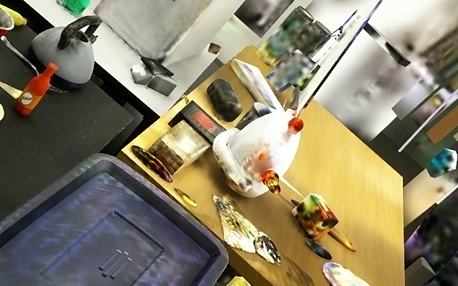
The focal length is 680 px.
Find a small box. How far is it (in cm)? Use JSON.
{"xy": [179, 140], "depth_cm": 142.7}
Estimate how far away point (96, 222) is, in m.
0.933
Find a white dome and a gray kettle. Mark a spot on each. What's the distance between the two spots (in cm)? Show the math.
White dome: at (260, 160), depth ≈ 145.3 cm
Gray kettle: at (59, 41), depth ≈ 136.0 cm
Offset across the image ≈ 47.2 cm
Depth offset = 145.3 - 136.0 = 9.3 cm
Straight-line distance = √(offset across the image² + depth offset²) = √(47.2² + 9.3²) = 48.1 cm
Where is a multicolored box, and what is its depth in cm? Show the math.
Location: (314, 213)
Edges: (302, 200), (326, 233)
Size in pixels = √((326 - 302)² + (233 - 200)²) = 41 px
Physical size ≈ 9.8 cm
Distance from the camera = focal length × physical size / size in pixels = 680 × 9.8 / 41 = 162.5 cm
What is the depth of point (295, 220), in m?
1.643
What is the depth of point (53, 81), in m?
1.395
